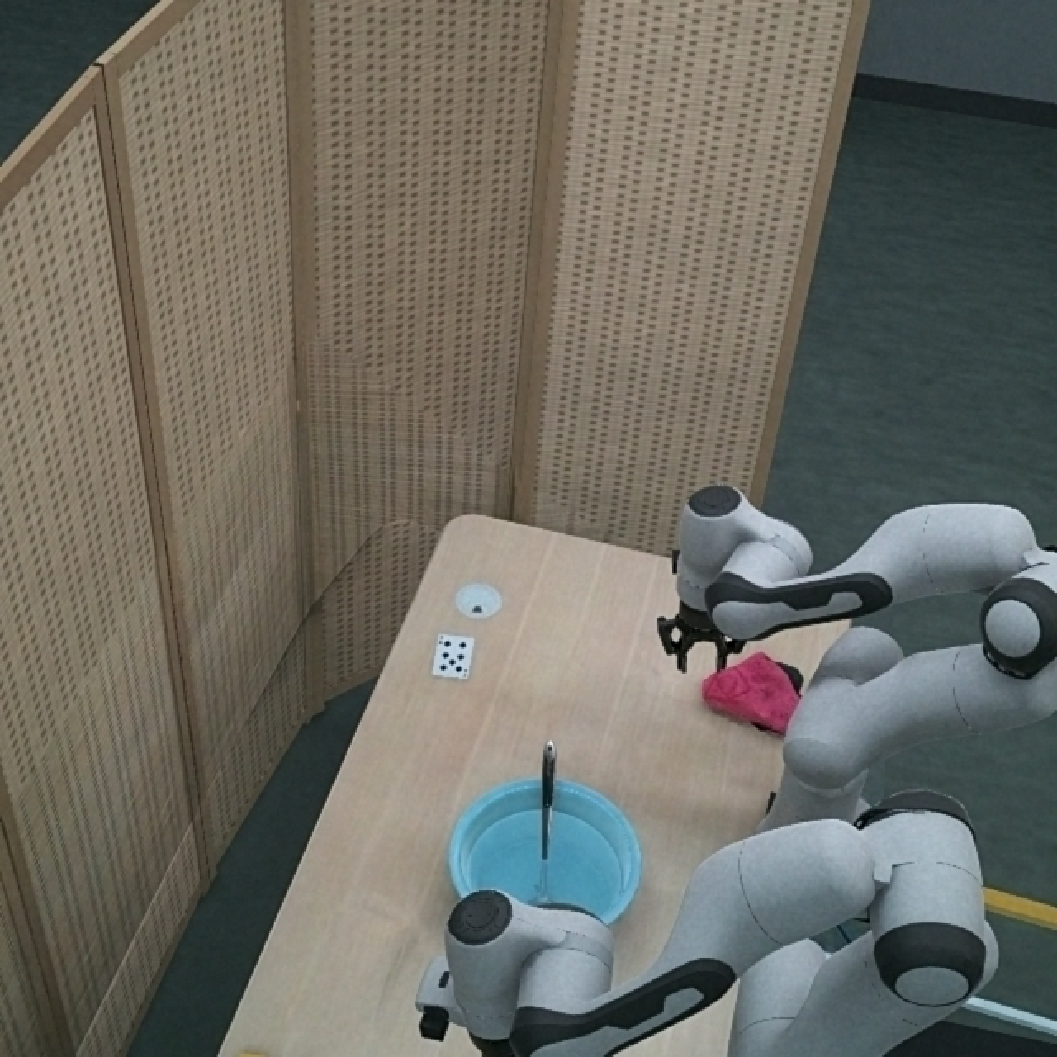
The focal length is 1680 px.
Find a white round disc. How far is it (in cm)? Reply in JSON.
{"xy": [471, 601], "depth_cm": 277.4}
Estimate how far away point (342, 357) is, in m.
2.92
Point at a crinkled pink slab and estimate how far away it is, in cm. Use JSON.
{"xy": [778, 697], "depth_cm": 263.0}
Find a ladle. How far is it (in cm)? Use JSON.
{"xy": [549, 782], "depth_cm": 239.6}
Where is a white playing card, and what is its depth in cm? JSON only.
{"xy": [445, 658], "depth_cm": 268.5}
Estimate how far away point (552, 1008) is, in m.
1.71
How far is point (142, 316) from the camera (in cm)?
224.8
